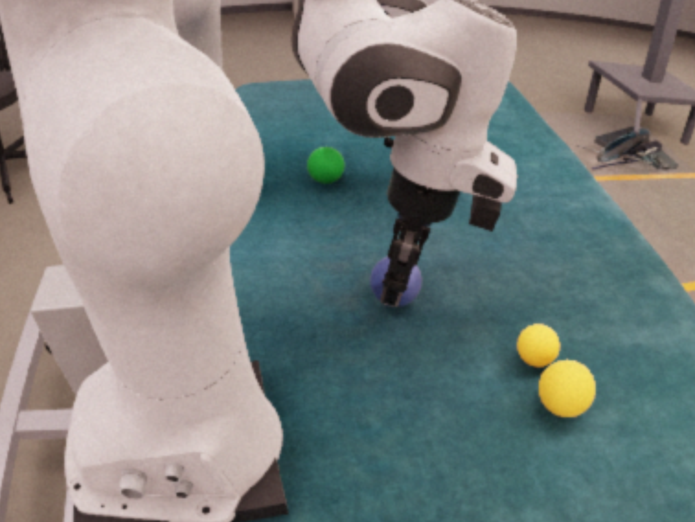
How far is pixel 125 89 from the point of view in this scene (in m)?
0.184

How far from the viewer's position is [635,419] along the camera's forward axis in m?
0.518

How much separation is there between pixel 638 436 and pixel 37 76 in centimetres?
61.5

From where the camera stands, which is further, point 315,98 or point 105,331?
point 315,98

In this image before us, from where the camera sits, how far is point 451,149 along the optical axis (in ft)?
1.568

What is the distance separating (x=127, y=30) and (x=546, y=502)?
505 mm

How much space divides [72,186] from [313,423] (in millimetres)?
406

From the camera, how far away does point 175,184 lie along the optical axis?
0.193 meters

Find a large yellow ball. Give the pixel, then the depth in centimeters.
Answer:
[567, 396], 49.3 centimeters

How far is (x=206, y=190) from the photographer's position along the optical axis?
20.2 cm

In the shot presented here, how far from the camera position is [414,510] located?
1.497 feet

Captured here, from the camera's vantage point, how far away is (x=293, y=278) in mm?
707

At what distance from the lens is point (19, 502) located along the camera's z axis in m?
1.120

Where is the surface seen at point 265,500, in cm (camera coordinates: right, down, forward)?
(-7.7, 21.1, 43.9)

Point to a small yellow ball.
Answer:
(545, 346)

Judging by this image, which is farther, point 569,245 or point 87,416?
point 569,245

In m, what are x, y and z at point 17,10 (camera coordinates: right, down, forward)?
(-0.181, -0.130, 0.228)

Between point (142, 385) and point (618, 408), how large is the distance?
1.603ft
